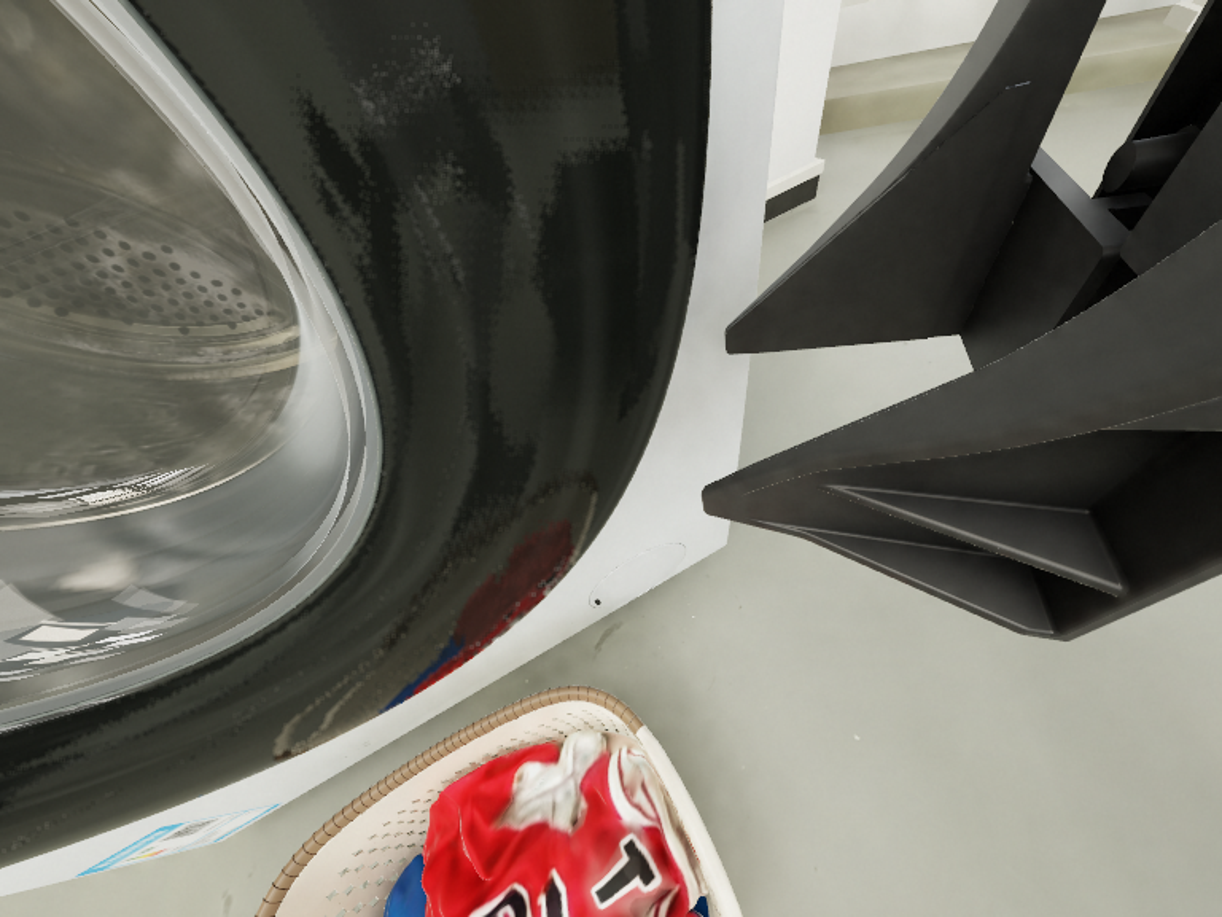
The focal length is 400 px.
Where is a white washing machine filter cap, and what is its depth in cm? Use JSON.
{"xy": [642, 578], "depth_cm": 40.2}
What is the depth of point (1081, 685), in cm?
35.0
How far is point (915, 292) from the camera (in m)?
0.131
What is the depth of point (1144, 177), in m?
0.083
